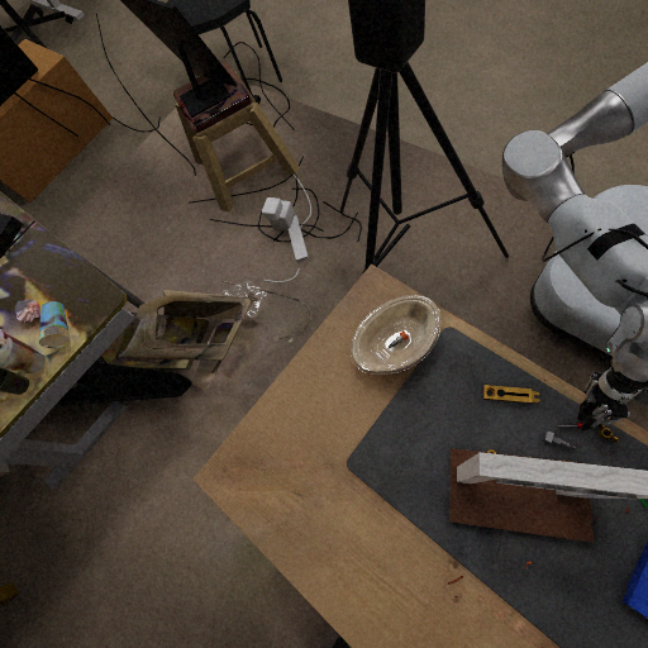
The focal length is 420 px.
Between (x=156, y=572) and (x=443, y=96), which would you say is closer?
(x=156, y=572)

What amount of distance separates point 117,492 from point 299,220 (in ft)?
4.81

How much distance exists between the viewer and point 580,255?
69.0 centimetres

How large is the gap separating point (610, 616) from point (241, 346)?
1514 mm

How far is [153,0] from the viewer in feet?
4.96

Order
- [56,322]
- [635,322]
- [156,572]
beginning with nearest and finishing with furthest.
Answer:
[635,322] → [56,322] → [156,572]

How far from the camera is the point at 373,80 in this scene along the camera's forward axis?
3.389 feet

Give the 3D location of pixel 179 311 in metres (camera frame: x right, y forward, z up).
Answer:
(-0.662, 1.922, 0.055)

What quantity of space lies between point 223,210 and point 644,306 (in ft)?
6.45

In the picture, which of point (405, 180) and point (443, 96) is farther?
point (443, 96)

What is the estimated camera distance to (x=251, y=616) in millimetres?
1494

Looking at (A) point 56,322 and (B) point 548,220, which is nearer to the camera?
(B) point 548,220

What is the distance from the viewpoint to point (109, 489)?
1769mm

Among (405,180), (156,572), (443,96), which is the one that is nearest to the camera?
(156,572)

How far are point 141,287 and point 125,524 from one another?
109.0 cm

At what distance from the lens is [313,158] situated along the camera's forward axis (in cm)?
223.3

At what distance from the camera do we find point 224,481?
95.7 centimetres

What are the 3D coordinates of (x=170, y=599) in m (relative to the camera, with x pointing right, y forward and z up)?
(-0.572, 1.566, -1.024)

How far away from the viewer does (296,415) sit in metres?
0.98

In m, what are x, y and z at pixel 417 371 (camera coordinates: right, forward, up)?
(0.213, 0.964, -0.109)

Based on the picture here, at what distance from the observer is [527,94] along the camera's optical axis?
6.972ft

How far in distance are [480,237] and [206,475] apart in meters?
1.51

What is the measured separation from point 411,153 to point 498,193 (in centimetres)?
47.5
